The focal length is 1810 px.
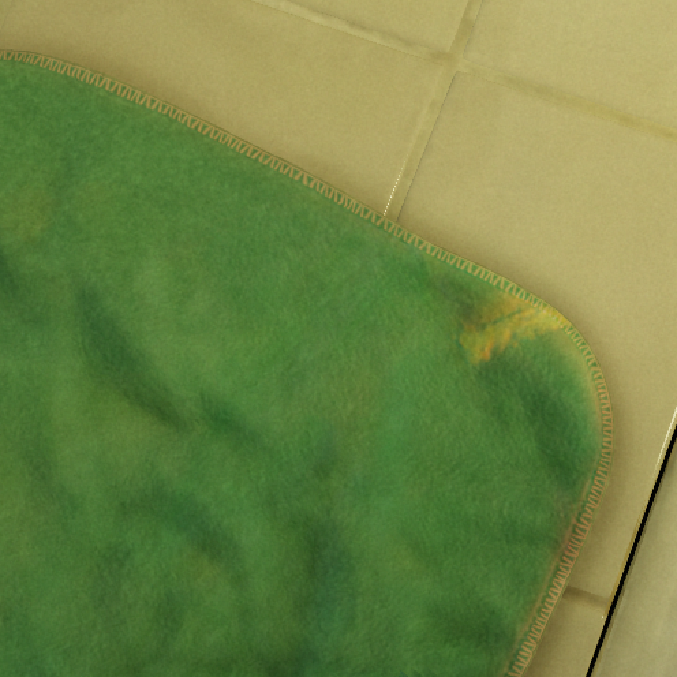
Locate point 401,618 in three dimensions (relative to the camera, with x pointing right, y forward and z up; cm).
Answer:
(1.5, 41.4, -6.4)

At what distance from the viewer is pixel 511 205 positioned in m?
0.435

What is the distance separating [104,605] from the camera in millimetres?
427

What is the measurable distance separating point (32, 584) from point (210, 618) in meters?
0.044

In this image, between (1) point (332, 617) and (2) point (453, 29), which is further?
(2) point (453, 29)

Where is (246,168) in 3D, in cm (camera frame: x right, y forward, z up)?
(-2.2, 43.9, 4.1)

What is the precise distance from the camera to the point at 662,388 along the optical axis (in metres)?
0.426

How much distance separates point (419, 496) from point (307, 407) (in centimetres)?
3.4

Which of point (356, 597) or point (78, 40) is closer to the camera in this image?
point (356, 597)

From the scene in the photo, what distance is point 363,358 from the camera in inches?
16.85

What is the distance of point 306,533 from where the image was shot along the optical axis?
0.423 meters

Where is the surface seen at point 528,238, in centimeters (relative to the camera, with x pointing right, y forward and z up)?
(4.6, 43.4, 2.4)

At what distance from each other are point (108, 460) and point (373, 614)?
7.3 centimetres

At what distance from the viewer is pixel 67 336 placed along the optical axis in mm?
434

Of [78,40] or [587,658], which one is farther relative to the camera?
[78,40]

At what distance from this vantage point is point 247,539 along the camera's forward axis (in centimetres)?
42.2

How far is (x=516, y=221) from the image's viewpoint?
1.425 feet

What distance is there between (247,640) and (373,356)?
73 millimetres

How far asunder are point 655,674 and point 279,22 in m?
0.182

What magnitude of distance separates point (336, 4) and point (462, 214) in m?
0.061

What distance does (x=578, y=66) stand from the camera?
43.9 cm
